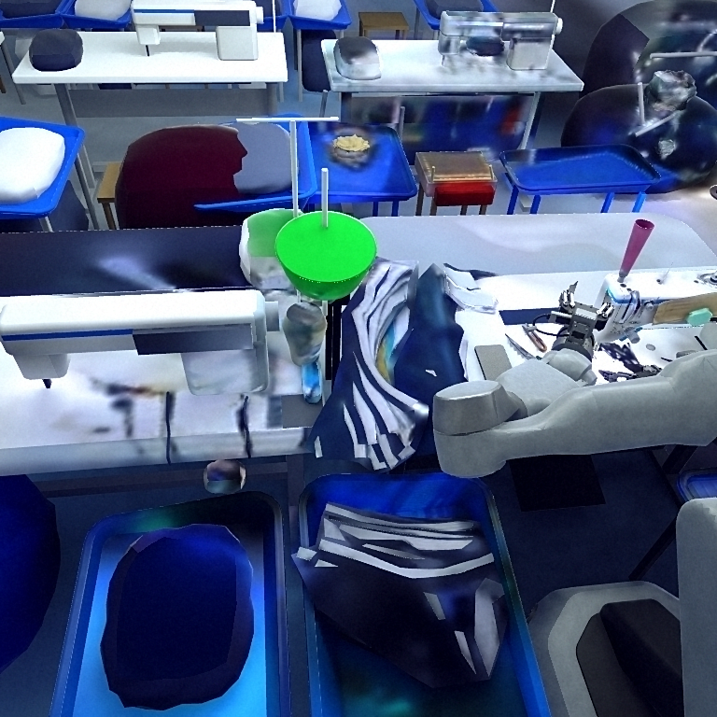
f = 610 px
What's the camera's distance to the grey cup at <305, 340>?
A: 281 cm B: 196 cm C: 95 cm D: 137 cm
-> D
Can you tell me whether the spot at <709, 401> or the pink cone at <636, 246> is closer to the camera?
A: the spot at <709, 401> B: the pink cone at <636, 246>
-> A
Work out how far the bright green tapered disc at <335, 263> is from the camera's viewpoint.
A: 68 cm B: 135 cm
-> B
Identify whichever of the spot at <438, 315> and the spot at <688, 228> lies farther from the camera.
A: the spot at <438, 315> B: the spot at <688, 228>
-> B
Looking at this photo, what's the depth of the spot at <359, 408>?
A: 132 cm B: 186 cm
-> A
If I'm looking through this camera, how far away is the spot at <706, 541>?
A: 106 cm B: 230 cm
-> A
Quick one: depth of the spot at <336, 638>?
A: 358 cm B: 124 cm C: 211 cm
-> B
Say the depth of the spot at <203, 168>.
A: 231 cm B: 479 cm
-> A
